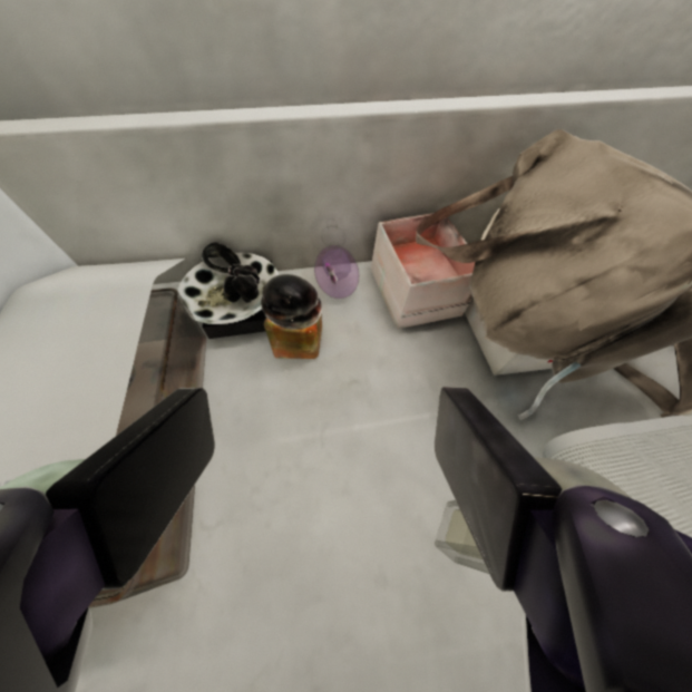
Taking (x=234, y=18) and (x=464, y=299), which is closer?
(x=234, y=18)

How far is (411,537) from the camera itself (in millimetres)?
202

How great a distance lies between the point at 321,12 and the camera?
0.196m

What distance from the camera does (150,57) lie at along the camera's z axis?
199mm

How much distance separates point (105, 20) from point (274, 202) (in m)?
0.144

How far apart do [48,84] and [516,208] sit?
35.2 cm

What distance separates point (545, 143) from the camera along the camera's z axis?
227 millimetres

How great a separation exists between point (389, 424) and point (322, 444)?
0.060 m

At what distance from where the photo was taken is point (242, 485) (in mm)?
218

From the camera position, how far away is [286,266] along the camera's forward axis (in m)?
0.344

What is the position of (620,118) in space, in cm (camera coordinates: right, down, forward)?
(25.5, -21.2, 26.7)

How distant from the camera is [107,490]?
0.145ft

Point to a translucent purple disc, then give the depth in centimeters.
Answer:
(337, 263), 29.8 centimeters

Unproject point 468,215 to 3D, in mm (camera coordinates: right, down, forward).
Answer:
(141, -150, 328)

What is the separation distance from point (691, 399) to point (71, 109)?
550 millimetres

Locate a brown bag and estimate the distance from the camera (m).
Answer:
(612, 274), 0.154 m

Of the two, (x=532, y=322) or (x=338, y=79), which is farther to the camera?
(x=338, y=79)

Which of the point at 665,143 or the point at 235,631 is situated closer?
the point at 235,631

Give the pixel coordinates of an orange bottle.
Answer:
(280, 339)

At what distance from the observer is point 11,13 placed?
0.570 feet

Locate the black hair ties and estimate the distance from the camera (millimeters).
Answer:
(243, 283), 260 millimeters
